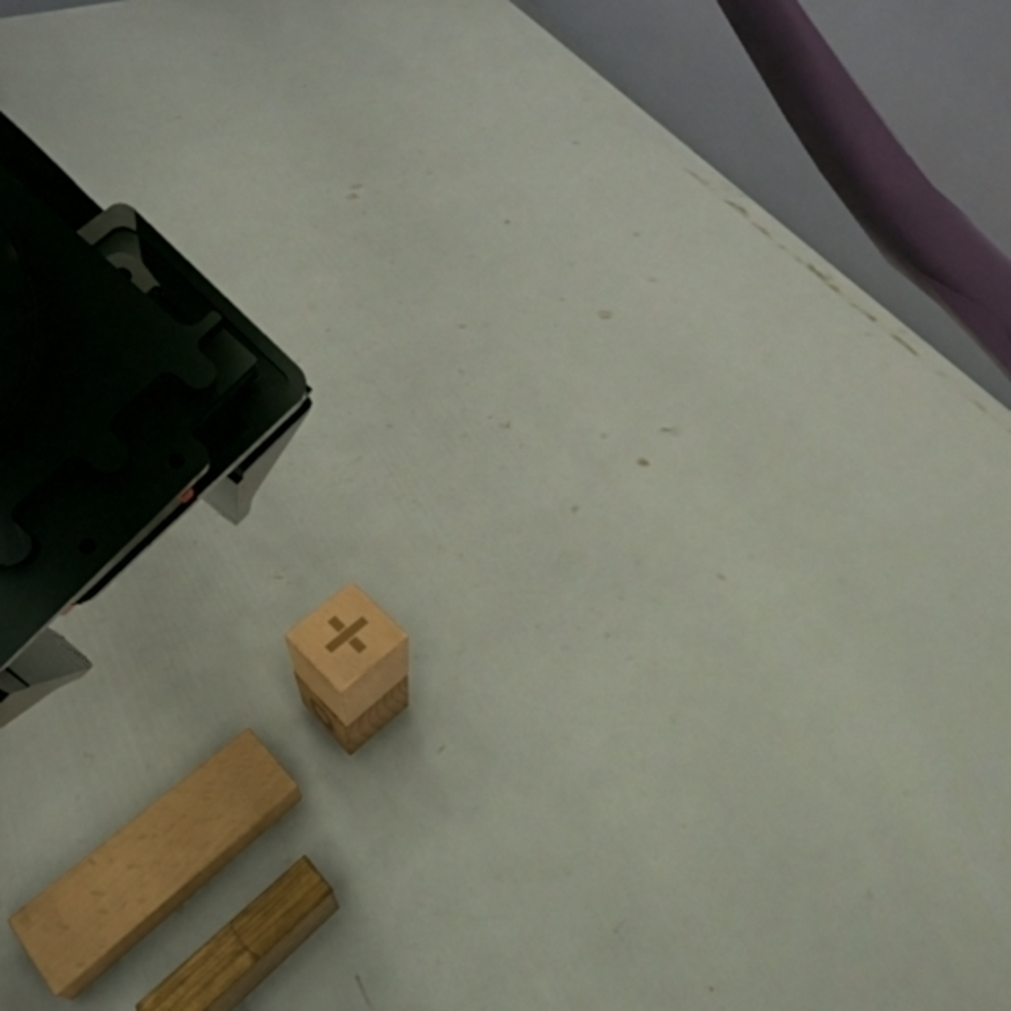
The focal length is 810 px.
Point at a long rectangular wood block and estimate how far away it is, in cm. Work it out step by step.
Location: (101, 931)
Opposite edges: (125, 825), (185, 901)
Apparent size = sqrt((185 - 125)**2 + (901 - 825)**2) = 97 px
Actual size ~ 3.3 cm
Depth = focal length * actual size / apparent size = 810 * 3.3 / 97 = 27.6 cm
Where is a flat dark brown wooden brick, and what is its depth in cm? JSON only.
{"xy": [299, 918], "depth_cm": 25.0}
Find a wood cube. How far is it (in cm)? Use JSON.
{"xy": [367, 638], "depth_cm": 27.4}
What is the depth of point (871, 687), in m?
0.348
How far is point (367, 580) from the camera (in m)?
0.356
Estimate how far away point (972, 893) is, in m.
0.302
